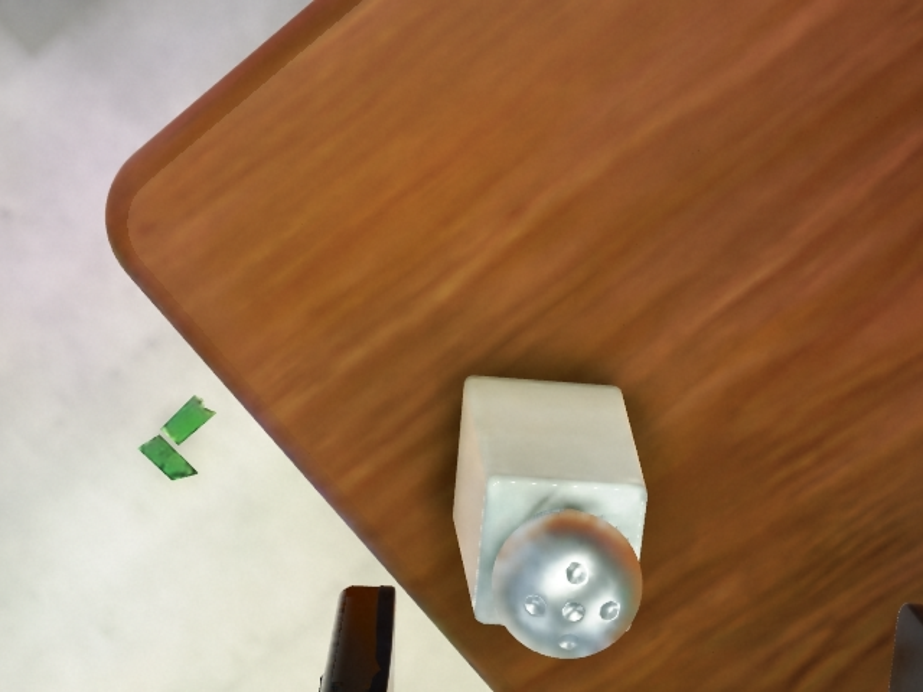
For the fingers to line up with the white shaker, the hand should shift 1.1 cm left.
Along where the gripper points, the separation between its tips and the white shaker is 3.6 cm.
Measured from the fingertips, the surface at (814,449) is 12.6 cm away.
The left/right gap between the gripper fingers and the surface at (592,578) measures 0.2 cm left.
